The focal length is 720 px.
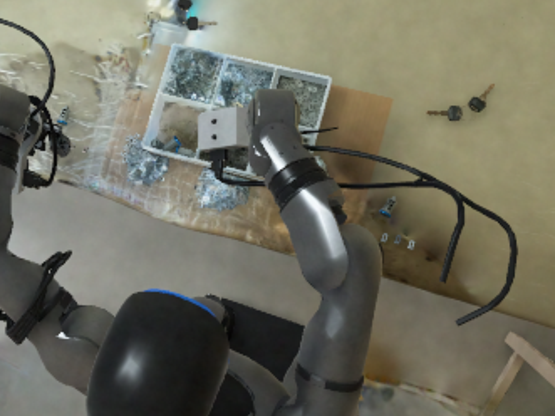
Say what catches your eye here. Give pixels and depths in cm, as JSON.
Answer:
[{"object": "white compartment tray", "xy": [171, 118], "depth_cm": 105.9}]

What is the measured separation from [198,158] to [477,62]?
1.344 feet

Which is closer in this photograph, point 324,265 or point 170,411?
point 170,411

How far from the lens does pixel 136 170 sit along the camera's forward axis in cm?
104.7

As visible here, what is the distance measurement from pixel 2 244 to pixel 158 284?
3.701 feet

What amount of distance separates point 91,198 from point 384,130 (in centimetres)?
109.1

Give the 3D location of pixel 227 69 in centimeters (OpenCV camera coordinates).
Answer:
(-7.3, -20.1, 104.2)

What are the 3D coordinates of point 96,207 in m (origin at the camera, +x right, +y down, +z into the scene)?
(-0.488, -0.001, 1.907)

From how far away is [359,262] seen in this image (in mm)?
715

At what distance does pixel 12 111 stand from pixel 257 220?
0.384m

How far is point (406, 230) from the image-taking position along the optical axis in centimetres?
101.5

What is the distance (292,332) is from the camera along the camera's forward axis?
1.838m

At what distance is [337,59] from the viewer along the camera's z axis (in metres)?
1.057

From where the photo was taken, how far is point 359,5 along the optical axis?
1067mm

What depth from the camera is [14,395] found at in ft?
6.272

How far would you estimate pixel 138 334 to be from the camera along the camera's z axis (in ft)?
1.993
